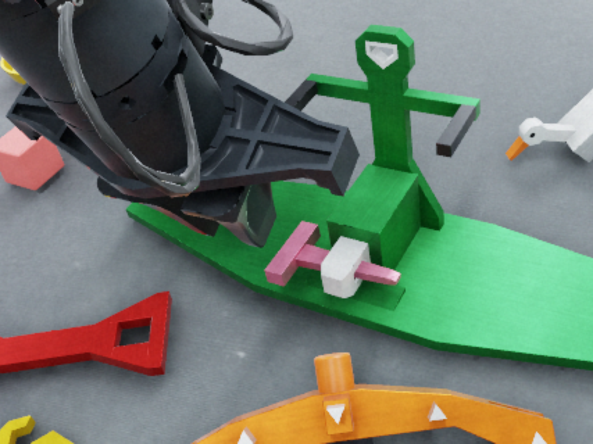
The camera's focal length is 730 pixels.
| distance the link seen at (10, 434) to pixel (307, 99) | 252 millimetres |
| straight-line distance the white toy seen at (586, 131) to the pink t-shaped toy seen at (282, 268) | 235 millimetres |
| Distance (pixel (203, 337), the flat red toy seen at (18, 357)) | 112 millimetres |
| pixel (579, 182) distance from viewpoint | 496 millimetres |
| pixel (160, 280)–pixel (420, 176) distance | 186 millimetres |
